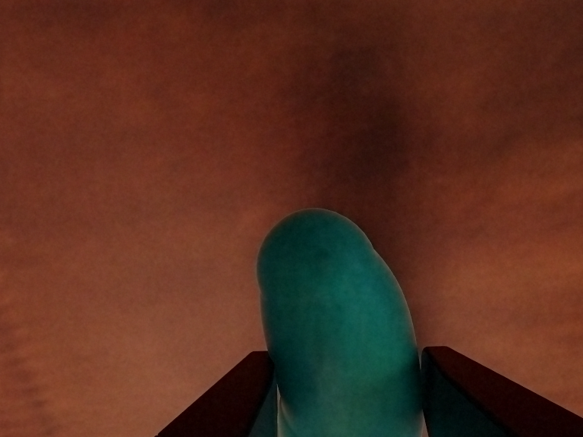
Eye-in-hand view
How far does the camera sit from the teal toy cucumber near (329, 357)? 93 mm
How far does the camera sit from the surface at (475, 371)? 93 mm
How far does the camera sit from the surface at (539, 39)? 107 mm
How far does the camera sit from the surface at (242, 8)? 111 mm
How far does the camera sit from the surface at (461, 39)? 108 mm
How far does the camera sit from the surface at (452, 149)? 117 mm
